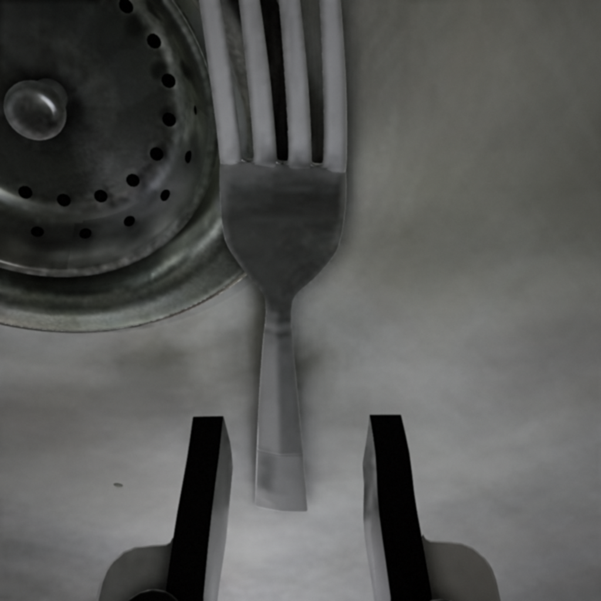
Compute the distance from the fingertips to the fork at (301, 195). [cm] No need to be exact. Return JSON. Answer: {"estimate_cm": 6}
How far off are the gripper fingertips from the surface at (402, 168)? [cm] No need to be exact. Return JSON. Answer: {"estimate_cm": 6}
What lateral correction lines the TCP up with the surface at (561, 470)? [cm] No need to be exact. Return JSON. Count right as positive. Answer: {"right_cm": 10}
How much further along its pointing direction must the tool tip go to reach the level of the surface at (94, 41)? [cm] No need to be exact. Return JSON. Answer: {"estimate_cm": 6}
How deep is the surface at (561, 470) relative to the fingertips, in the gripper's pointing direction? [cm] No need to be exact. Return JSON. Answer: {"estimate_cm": 4}
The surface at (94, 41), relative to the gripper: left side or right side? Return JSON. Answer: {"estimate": "left"}
